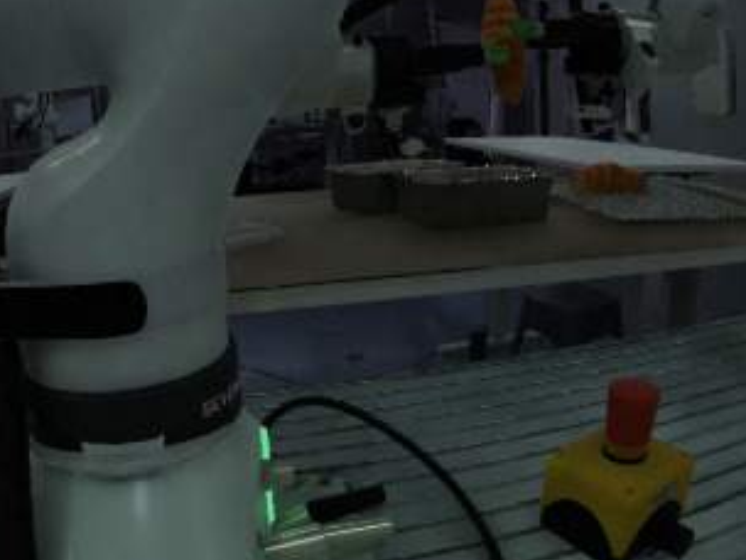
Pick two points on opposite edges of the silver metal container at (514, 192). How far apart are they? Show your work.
Physical size ≈ 18.3 cm
Edges: (400, 202), (549, 193)
Size in the image = √((549 - 400)² + (202 - 193)²) = 149 px
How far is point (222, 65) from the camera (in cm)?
25.3
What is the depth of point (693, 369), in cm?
58.7
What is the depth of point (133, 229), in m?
0.268
